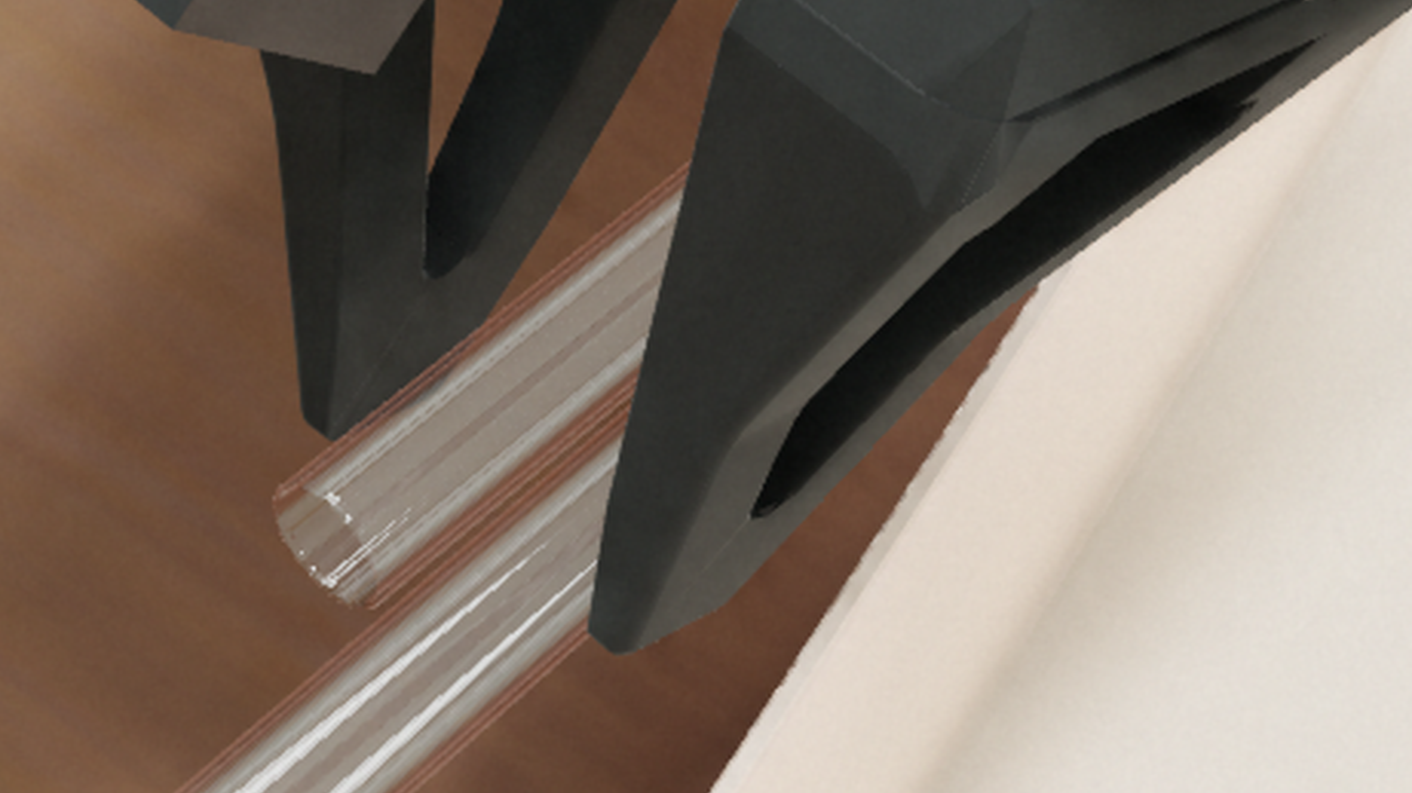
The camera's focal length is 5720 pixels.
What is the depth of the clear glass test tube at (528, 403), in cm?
46.1
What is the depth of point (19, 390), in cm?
54.6
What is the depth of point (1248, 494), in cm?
52.9
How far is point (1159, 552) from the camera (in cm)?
52.6
